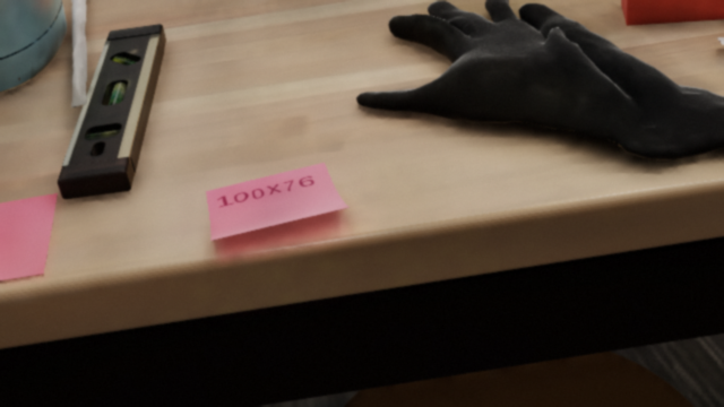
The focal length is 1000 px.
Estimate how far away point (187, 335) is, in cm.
57.7
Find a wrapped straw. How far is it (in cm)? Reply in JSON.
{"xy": [77, 36], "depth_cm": 78.6}
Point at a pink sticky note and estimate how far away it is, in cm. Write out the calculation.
Location: (287, 201)
Opposite edges: (209, 215), (334, 185)
Span in the image = √((334 - 209)² + (215 - 185)²) = 129 px
Actual span ≈ 7.5 cm
Distance = focal length · actual span / span in the image = 1000 · 7.5 / 129 = 58.1 cm
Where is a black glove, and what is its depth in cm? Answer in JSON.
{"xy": [560, 76], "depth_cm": 60.7}
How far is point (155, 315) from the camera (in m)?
0.56
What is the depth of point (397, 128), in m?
0.64
